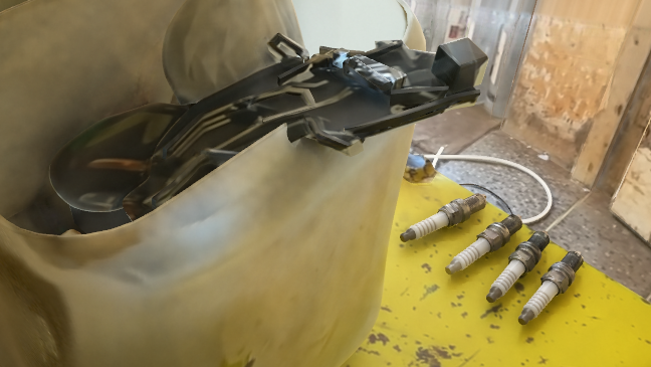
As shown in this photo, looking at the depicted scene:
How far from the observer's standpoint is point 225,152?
0.28m

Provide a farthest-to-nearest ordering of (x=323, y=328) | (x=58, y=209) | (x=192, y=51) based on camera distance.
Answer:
1. (x=58, y=209)
2. (x=323, y=328)
3. (x=192, y=51)

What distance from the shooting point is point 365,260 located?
373 millimetres

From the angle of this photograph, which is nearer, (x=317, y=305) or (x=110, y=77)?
(x=317, y=305)

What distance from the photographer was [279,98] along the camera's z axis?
11.74 inches

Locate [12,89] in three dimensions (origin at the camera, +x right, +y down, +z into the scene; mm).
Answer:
(-148, -44, 349)

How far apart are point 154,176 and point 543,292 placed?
1.117 ft

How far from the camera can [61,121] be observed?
37.7 cm

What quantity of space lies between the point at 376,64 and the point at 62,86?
0.17 metres

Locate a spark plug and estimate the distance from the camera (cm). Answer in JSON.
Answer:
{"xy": [492, 233], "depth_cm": 56.2}

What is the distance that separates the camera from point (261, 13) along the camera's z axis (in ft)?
1.03

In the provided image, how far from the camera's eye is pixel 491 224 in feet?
1.87

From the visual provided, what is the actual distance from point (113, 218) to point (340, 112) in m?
0.13

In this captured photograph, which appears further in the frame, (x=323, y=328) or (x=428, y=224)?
(x=428, y=224)

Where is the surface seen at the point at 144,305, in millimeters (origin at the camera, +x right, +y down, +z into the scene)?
(-61, 41, 243)

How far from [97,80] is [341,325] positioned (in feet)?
0.60

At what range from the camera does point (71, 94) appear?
1.232 feet

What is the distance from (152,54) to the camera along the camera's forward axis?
40.3 cm
